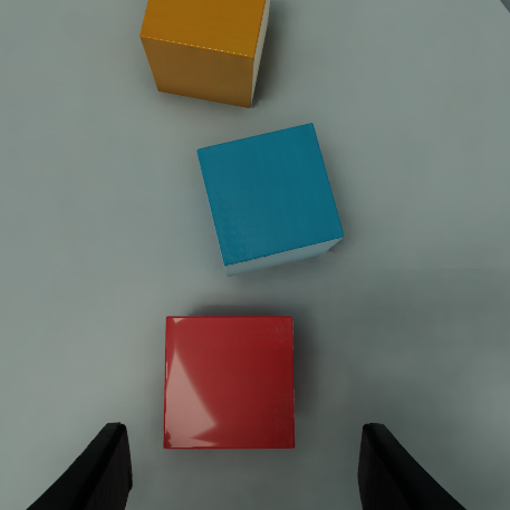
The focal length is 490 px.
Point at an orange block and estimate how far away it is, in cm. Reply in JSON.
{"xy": [209, 7], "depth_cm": 16.5}
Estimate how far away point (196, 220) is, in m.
0.20
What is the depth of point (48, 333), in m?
0.19
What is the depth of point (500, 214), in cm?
19.6
